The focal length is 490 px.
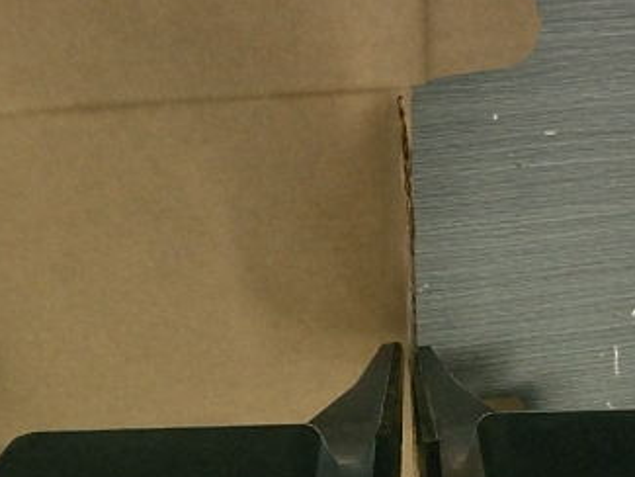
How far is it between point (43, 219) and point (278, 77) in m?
0.073

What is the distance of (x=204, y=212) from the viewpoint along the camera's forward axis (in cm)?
13.3

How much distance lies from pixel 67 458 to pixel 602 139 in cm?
18.6

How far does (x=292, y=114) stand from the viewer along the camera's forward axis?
0.116m

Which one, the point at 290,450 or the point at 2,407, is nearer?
the point at 290,450

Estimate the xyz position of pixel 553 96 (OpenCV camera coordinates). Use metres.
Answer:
(0.084, -0.050, 0.162)

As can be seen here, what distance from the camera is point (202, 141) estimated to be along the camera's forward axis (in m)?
0.122

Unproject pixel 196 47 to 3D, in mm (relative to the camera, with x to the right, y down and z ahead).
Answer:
(-25, -41, 109)

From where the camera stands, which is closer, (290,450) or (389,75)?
(290,450)

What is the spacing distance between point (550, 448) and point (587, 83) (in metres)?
0.168

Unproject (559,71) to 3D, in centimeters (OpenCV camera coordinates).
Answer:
(8.4, -5.8, 15.9)

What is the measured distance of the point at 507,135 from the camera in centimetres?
16.9

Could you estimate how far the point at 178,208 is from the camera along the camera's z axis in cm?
13.2

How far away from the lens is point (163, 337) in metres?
0.159

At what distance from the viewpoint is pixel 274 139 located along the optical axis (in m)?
0.120

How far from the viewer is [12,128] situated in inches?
4.87

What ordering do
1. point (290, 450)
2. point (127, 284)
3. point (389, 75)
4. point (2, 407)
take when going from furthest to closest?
point (2, 407), point (127, 284), point (389, 75), point (290, 450)

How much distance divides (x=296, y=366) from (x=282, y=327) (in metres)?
0.018

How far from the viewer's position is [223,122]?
118mm

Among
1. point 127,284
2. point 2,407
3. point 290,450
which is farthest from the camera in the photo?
point 2,407

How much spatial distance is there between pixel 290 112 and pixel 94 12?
0.043 metres

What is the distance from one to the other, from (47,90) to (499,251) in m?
0.152

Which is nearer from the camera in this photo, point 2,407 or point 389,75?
point 389,75
